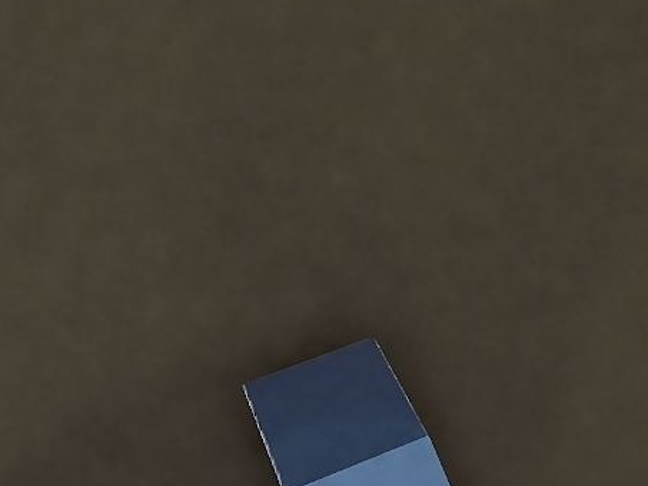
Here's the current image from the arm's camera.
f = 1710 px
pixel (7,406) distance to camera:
12.6cm.
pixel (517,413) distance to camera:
12.8cm.
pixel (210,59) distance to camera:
12.8cm.
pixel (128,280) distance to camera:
12.7cm.
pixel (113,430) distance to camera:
12.6cm.
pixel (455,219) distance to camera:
12.9cm.
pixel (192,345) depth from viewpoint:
12.7cm.
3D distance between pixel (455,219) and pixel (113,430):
3.0cm.
